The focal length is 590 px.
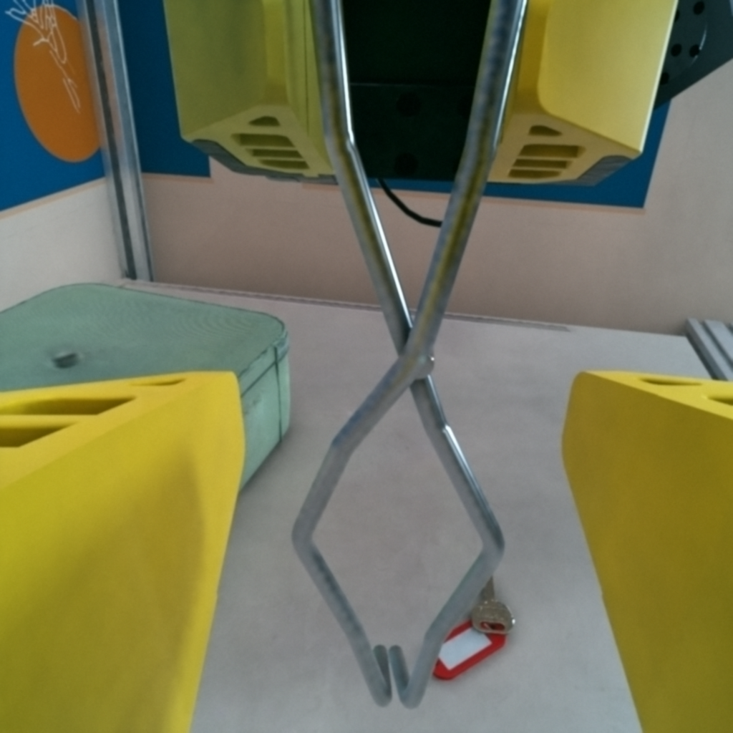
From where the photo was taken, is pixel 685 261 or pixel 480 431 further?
pixel 685 261

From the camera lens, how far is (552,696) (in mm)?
307

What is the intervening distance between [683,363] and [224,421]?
0.66 meters

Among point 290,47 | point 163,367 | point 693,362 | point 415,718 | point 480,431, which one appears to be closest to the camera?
point 290,47

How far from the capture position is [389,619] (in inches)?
13.54

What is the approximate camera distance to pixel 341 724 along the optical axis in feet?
0.95

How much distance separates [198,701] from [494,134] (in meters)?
0.31

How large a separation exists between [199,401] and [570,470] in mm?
52

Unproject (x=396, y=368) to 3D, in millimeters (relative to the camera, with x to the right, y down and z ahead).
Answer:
(5, 0, 105)

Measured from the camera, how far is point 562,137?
0.10 m

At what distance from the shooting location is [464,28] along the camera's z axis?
14.8cm

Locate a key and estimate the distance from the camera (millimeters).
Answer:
(466, 649), 326 millimeters

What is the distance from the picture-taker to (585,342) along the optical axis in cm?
66.4

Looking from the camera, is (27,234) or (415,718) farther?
(27,234)

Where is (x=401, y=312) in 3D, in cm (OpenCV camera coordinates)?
(0.6, -0.9, 10.4)

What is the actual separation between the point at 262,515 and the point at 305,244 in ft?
1.49

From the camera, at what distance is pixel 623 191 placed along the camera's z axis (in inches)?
26.66

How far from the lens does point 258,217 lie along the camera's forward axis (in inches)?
30.53
